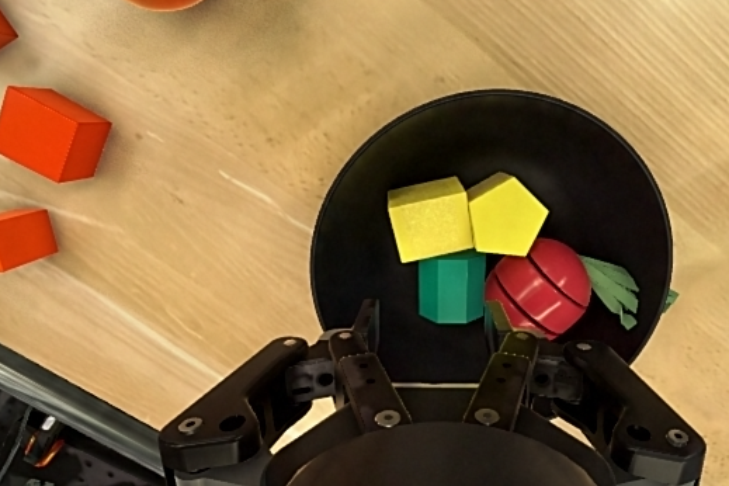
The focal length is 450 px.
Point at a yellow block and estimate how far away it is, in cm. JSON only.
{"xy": [420, 217], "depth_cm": 22.5}
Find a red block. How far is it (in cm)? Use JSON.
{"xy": [31, 240], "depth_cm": 26.1}
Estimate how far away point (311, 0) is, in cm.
23.6
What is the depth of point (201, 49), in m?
0.243
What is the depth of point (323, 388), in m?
0.160
